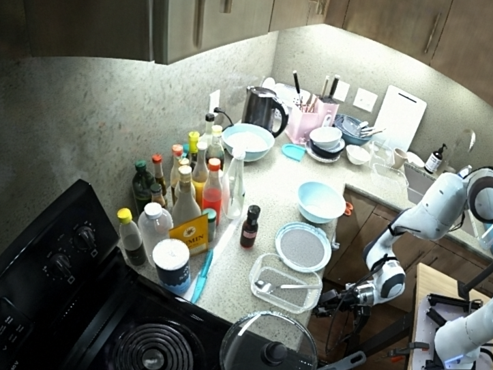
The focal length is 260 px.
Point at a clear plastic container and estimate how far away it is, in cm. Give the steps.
Pixel: (263, 267)
Edge pixels: (251, 268), (318, 298)
Apparent size = √((318 - 251)² + (298 - 268)²) = 73 px
True size ≈ 19.7 cm
Depth = focal length × true size / apparent size = 260 × 19.7 / 73 = 70.2 cm
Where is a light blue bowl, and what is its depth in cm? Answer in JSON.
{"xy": [320, 210], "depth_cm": 94.5}
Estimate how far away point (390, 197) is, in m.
1.068
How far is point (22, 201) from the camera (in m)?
0.383
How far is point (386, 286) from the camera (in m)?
0.673
